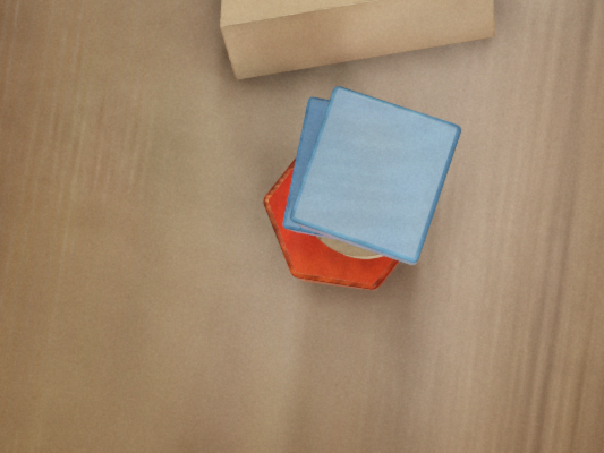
The camera is separated from the blue cube located at (346, 180) by 31.0cm.
The photo places the point at (528, 144) at a depth of 43.7cm.
Relative to the camera, the point at (255, 365) sits at a depth of 44.0cm.
